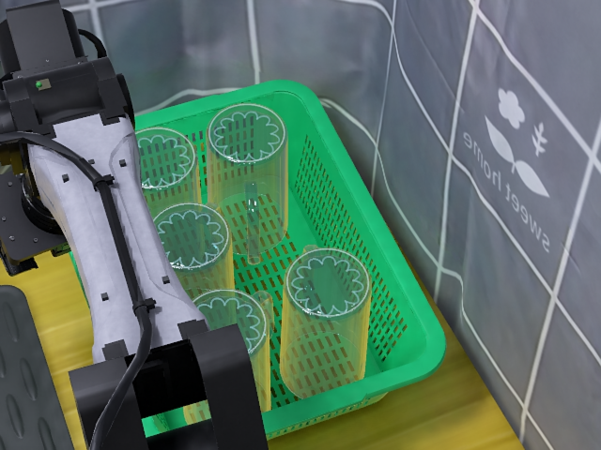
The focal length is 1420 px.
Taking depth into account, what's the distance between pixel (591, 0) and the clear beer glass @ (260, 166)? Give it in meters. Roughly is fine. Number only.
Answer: 0.43
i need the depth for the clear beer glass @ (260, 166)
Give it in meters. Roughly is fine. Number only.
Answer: 1.23
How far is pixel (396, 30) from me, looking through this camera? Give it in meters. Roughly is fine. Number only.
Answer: 1.20
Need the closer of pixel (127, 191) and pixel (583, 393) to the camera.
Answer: pixel (127, 191)
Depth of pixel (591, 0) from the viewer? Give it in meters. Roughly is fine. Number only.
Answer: 0.86
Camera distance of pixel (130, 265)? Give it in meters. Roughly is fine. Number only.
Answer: 0.76
